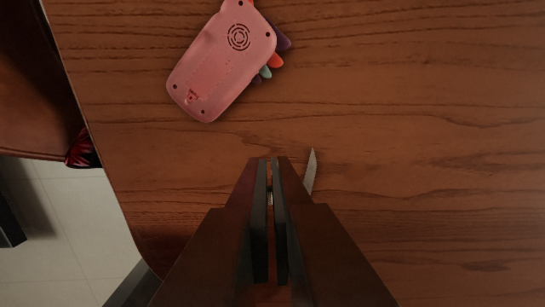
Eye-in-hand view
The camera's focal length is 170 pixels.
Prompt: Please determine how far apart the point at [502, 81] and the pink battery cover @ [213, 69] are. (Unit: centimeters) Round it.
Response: 35

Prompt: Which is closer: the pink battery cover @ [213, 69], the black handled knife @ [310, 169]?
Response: pink battery cover

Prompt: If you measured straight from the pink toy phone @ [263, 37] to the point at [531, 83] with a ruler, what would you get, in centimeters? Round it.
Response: 34

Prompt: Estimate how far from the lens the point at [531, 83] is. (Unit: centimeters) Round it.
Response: 21

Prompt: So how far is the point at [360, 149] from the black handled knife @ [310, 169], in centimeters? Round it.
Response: 7

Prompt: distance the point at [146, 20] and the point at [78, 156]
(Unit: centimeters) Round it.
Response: 21

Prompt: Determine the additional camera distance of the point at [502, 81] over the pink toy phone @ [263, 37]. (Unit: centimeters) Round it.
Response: 4

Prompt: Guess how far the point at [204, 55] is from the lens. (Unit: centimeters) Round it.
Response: 17

